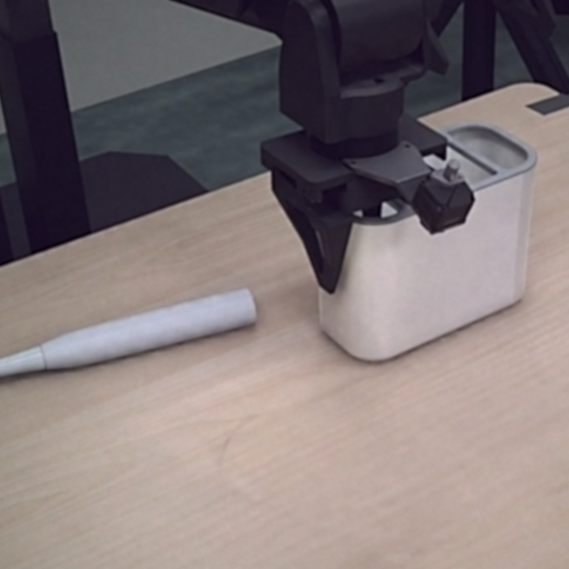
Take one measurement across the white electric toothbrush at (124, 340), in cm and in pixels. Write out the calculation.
Real size ≈ 2.4 cm
Edges: (119, 319), (128, 353)
Apparent size = √((128 − 119)² + (353 − 319)²) = 35 px
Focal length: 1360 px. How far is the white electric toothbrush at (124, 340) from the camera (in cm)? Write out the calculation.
Depth = focal length × real size / apparent size = 1360 × 2.4 / 35 = 93.3 cm
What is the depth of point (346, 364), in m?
0.905
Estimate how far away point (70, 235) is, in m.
1.531
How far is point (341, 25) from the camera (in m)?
0.755
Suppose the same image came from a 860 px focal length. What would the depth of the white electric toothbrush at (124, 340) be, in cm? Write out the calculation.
Depth = focal length × real size / apparent size = 860 × 2.4 / 35 = 59.0 cm
